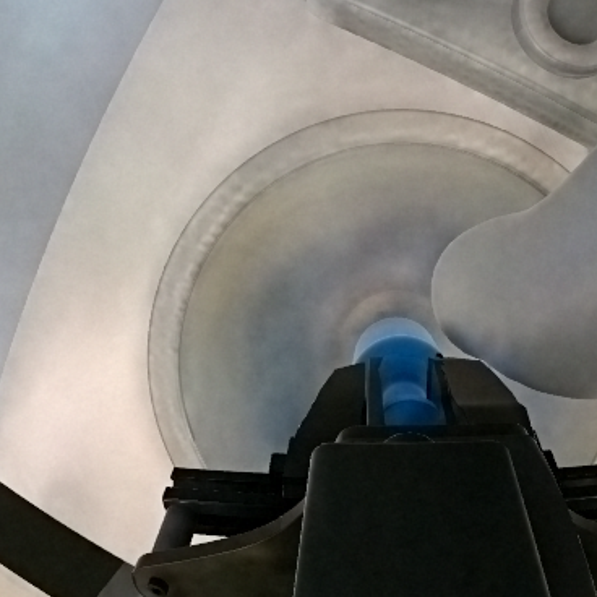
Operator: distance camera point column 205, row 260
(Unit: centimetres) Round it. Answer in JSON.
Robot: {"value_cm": 19}
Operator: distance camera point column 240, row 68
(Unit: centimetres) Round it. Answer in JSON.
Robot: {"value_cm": 18}
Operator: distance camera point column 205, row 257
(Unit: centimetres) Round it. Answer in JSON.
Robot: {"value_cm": 19}
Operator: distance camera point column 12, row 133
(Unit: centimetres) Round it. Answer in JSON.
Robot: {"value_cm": 15}
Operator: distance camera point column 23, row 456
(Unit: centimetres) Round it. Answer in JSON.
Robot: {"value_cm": 21}
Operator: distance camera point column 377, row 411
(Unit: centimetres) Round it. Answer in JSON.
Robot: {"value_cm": 12}
